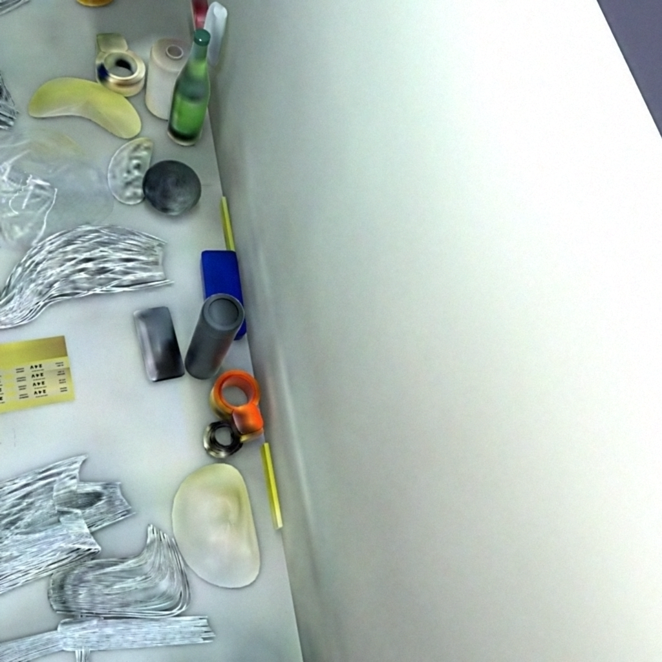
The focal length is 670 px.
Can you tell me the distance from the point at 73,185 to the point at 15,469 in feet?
1.765

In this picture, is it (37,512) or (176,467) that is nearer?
(37,512)

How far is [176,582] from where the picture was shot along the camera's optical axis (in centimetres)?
107.9

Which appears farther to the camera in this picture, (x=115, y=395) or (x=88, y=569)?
(x=115, y=395)

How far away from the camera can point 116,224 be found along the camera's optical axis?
51.40 inches

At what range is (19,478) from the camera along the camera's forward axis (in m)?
1.067

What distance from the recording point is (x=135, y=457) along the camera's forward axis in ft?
3.756

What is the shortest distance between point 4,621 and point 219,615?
0.319 metres

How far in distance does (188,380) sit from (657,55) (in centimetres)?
113.3

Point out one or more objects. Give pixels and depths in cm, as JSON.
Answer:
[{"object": "pale yellow rounded sheet", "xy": [222, 518], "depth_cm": 109.8}, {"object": "tape dispenser", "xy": [106, 43], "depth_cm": 141.7}]

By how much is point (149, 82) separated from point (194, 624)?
3.401ft

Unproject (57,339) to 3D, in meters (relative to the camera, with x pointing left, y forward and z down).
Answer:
(0.483, 1.180, 0.014)

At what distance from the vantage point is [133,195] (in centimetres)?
133.2

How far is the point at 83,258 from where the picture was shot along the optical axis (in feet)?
3.937

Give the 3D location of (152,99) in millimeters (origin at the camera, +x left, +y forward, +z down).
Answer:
(372, 1396, -484)

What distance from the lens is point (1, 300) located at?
1.152 m

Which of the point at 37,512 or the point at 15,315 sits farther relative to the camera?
the point at 15,315

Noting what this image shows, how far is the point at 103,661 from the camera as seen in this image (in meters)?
1.013
